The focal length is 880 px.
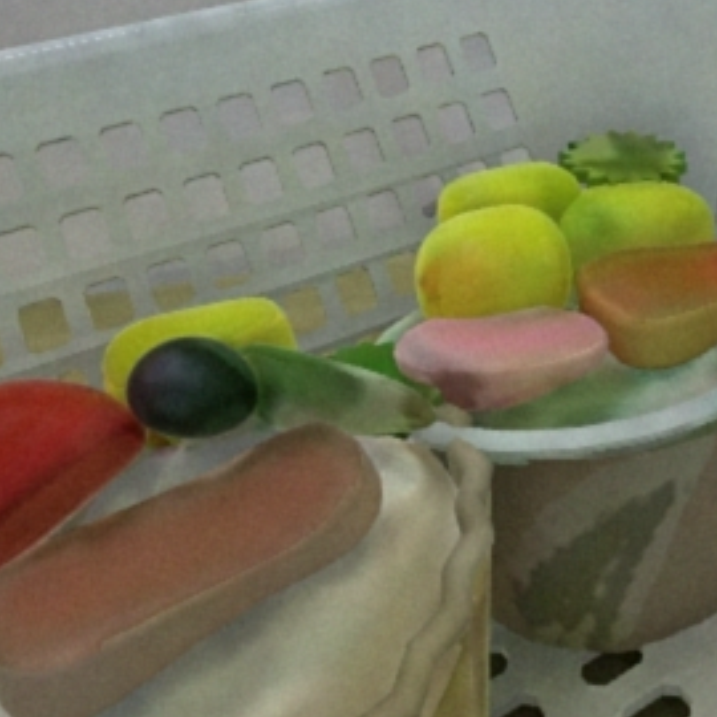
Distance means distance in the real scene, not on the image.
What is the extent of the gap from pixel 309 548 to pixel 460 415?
0.033 meters

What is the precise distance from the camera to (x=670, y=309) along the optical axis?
116 millimetres

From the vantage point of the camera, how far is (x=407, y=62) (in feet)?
0.527

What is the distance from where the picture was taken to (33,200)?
148mm

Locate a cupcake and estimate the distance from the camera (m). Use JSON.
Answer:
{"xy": [675, 341], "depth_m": 0.115}

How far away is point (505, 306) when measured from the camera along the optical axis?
124mm

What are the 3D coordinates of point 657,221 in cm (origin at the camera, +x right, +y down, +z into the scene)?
(4.7, -2.1, 13.2)

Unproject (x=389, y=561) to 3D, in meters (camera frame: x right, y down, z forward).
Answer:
(0.004, 0.020, 0.100)

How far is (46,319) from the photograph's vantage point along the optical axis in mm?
348

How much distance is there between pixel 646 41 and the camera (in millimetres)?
159

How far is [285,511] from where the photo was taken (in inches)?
3.76

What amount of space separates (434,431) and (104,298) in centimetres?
26.0

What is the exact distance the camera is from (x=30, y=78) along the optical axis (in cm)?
14.7
